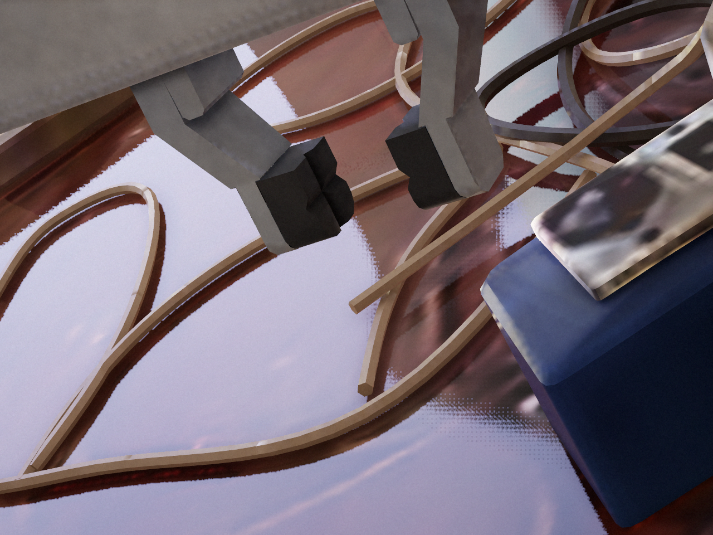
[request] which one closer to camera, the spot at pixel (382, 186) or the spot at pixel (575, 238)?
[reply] The spot at pixel (575, 238), by the look of it.
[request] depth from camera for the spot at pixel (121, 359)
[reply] 744 millimetres.
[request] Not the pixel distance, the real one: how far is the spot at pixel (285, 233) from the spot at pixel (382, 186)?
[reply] The distance is about 382 millimetres.
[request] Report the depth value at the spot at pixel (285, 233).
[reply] Maybe 386 millimetres.
